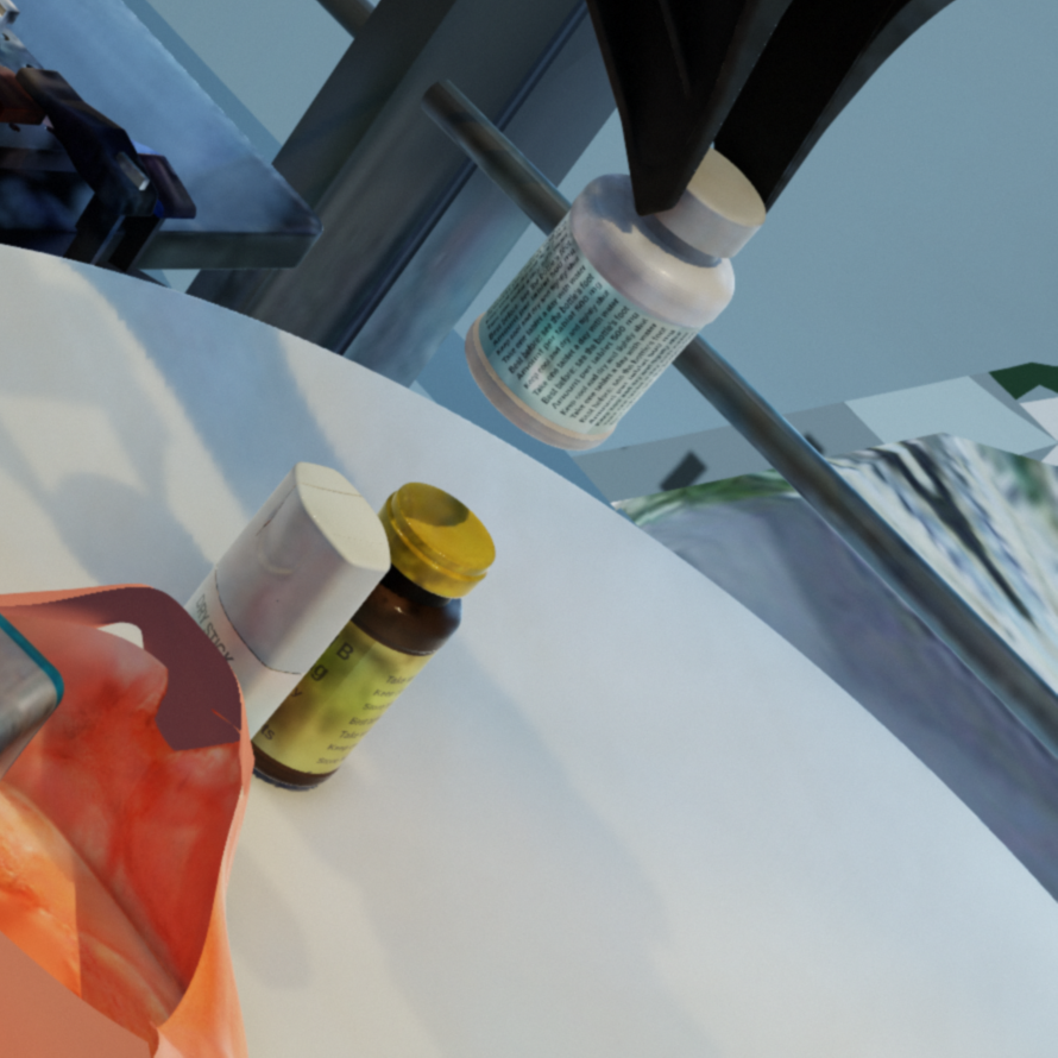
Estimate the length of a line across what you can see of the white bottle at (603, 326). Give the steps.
Real size ≈ 5.3 cm
Edges: (526, 261), (660, 374)
Size in the image = sqrt((660 - 526)^2 + (374 - 261)^2) = 175 px
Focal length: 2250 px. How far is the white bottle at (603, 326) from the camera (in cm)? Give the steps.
Distance = focal length * real size / size in the image = 2250 * 5.3 / 175 = 68.1 cm
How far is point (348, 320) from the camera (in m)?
2.101
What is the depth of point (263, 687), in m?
0.680
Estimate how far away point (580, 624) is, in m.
0.979
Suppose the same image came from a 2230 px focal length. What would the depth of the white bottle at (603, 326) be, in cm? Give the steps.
Distance = focal length * real size / size in the image = 2230 * 5.3 / 175 = 67.5 cm
